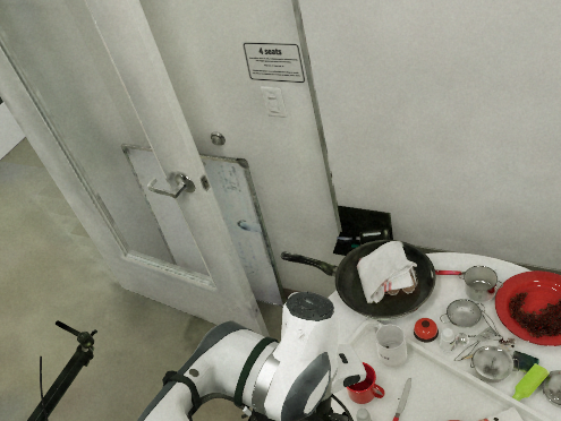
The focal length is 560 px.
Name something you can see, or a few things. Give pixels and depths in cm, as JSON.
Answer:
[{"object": "white towel", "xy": [375, 271], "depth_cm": 176.9}, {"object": "white mug", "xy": [394, 335], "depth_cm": 160.7}, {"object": "small metal bowl", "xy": [462, 315], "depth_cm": 165.9}, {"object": "red mug", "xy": [365, 398], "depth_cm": 150.4}, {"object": "green bottle", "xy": [526, 386], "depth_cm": 144.6}, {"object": "large red plate", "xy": [549, 285], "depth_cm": 166.9}]

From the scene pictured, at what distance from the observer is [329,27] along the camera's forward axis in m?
1.590

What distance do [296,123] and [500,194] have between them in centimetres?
69.5

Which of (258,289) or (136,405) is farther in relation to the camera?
(258,289)

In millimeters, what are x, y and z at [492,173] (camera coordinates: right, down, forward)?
(647, -112, 1720)

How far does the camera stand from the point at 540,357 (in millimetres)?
1527

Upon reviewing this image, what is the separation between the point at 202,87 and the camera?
6.452 ft

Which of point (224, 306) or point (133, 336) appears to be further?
point (133, 336)

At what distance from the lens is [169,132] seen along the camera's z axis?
180.6cm

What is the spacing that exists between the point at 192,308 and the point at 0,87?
1280mm

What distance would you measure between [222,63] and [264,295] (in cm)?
126.0

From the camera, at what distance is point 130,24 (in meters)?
1.541

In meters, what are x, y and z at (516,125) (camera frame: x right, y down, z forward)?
(0.657, -0.239, 1.571)

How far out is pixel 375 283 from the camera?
1741 mm

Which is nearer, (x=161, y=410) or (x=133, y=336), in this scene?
(x=161, y=410)

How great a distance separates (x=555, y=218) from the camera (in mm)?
1746

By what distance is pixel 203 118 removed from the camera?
2.075m

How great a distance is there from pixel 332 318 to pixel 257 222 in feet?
5.199
